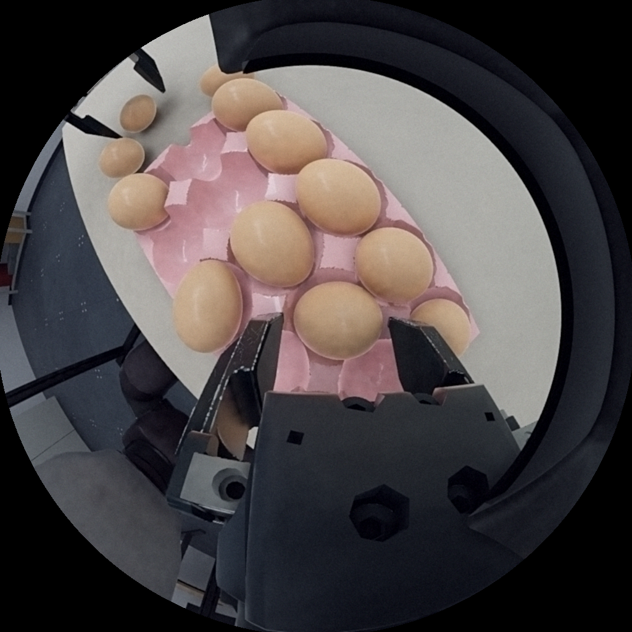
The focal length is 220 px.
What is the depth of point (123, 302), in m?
0.142
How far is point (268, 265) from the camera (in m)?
0.097
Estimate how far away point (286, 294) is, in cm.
11.0
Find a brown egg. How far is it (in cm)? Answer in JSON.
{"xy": [349, 311], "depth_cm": 9.1}
